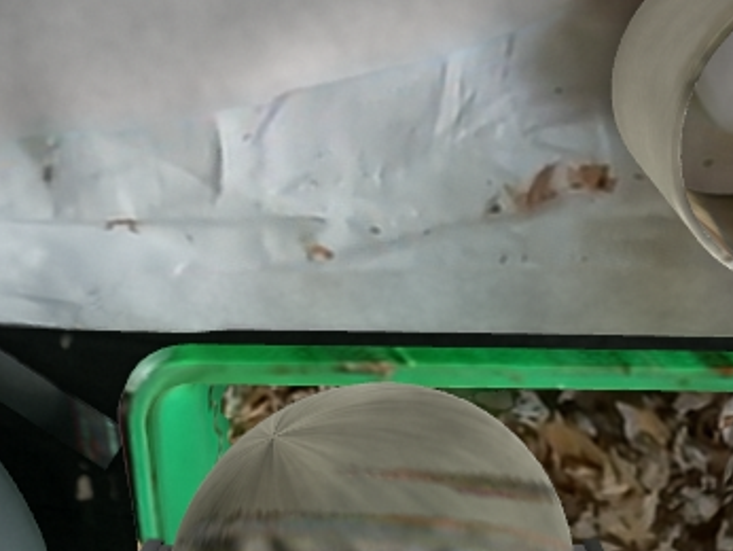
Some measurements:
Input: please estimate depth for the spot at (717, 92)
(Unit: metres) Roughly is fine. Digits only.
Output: 0.34
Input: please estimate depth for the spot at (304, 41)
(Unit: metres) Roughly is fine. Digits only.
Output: 0.34
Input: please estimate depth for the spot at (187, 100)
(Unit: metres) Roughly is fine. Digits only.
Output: 0.35
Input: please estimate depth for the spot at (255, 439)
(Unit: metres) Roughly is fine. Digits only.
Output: 0.19
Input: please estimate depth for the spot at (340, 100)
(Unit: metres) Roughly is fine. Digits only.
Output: 0.35
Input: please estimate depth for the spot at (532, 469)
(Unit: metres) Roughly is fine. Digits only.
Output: 0.19
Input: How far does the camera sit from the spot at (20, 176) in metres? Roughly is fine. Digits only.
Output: 0.37
